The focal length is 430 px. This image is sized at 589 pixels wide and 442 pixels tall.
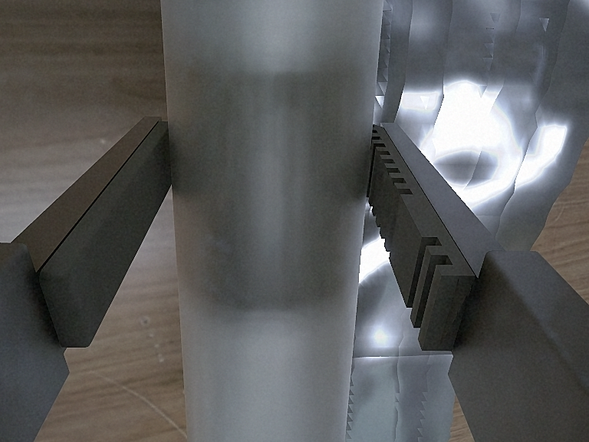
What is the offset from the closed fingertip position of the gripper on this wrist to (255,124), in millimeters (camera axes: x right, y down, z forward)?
(-1, 1, -26)

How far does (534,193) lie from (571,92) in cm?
2.8

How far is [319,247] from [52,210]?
4.4 cm

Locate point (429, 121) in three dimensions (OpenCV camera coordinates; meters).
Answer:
(0.037, -0.028, 0.120)

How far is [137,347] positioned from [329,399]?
15.3cm

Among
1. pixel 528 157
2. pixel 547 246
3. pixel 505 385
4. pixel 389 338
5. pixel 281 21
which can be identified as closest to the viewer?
pixel 505 385

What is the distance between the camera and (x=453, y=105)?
11.8cm

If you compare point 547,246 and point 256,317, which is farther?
point 547,246

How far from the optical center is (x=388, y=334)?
141 millimetres

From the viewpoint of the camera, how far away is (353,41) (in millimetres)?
72

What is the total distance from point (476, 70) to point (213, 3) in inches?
3.05

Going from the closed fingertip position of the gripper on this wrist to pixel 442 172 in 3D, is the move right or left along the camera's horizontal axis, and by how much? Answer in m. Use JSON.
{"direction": "right", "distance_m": 0.048}

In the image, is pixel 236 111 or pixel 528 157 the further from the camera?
pixel 528 157

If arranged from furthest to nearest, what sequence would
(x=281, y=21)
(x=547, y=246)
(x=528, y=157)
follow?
1. (x=547, y=246)
2. (x=528, y=157)
3. (x=281, y=21)

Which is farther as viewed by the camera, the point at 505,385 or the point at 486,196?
the point at 486,196

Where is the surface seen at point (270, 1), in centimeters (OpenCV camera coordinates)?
(-0.4, -3.3, 6.5)

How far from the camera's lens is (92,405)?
21.9 centimetres

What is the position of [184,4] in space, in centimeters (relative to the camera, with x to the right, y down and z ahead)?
(-1.8, -3.5, 6.9)

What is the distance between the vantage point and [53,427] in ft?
0.705

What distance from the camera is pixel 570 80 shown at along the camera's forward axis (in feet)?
0.376

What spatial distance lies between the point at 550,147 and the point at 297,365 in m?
0.092

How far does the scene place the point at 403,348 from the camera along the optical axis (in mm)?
143

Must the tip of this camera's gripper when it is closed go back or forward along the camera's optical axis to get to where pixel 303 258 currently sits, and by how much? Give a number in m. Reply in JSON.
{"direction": "back", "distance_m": 0.017}

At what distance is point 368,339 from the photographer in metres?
0.142

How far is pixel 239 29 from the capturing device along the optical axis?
0.066 meters

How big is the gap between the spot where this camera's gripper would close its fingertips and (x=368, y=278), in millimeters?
58

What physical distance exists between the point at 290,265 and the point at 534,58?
0.289ft
